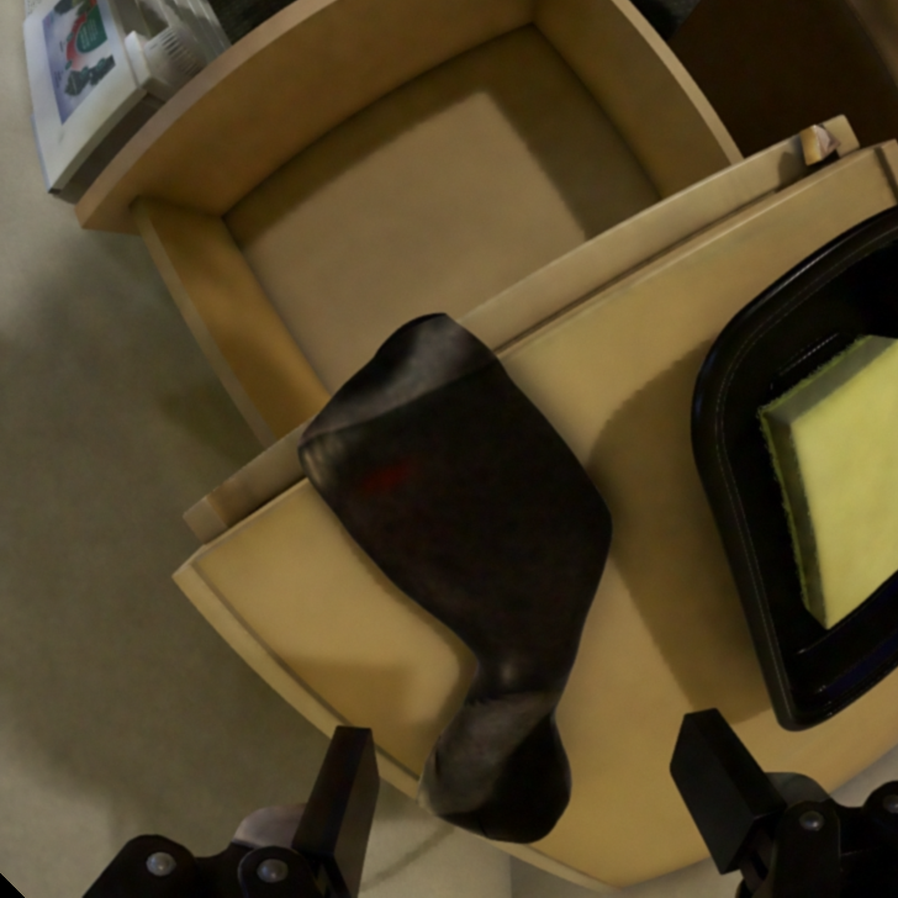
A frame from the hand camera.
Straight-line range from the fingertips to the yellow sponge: 14 cm.
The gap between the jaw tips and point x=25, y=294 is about 40 cm.
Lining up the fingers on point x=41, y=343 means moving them 32 cm left and 13 cm up.
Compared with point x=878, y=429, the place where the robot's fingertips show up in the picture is lower.
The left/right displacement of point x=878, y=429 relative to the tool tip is 14 cm right.
